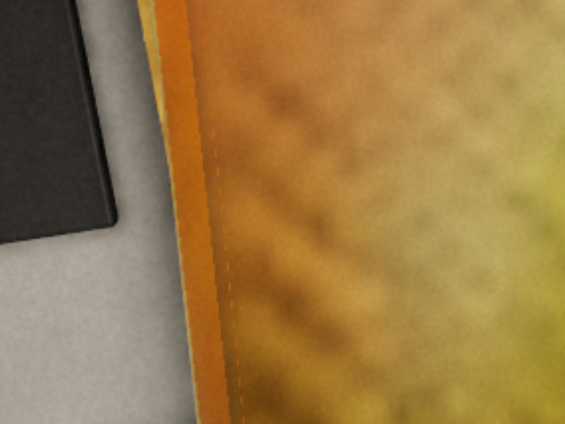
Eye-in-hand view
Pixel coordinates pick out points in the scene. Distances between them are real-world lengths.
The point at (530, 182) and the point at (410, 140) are 8 mm apart.
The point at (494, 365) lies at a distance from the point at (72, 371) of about 719 mm.
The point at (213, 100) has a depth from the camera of 95 mm.
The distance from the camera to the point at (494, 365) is 95 mm.
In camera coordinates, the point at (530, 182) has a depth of 93 mm.
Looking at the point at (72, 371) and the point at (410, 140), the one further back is the point at (72, 371).
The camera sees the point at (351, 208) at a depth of 95 mm.
